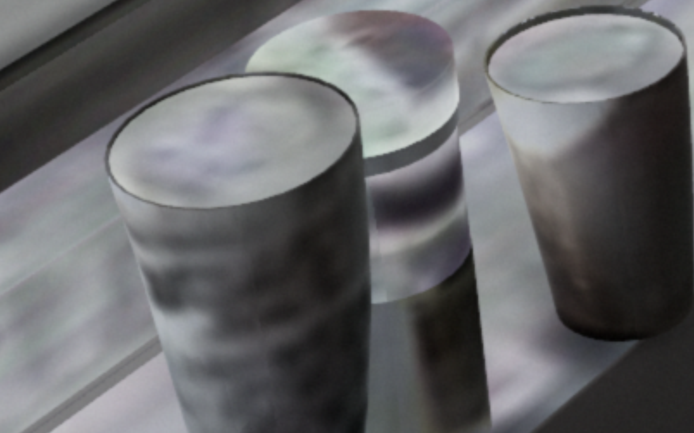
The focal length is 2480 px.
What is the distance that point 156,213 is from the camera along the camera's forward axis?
0.682 metres

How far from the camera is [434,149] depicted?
771 mm

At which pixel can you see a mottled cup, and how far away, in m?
(228, 187), 0.683 m

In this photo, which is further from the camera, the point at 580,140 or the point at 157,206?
the point at 580,140

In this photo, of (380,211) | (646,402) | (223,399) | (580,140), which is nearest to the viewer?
(223,399)

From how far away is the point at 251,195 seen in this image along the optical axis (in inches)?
26.66

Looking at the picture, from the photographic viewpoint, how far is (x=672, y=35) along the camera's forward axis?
85.4 centimetres

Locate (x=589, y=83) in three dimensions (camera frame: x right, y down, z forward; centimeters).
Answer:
(8.1, -4.5, 83.4)

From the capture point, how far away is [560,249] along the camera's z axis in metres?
0.866

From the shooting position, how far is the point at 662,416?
0.909 m

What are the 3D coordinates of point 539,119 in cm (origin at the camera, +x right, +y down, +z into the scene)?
(6.4, -3.2, 82.9)

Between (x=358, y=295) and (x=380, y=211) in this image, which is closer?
(x=358, y=295)

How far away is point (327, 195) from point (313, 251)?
17 mm

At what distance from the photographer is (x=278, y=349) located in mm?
709

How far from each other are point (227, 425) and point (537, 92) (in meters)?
0.176

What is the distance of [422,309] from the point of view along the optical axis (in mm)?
793

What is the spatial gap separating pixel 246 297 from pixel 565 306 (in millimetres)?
220

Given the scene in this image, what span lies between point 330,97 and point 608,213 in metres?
0.162
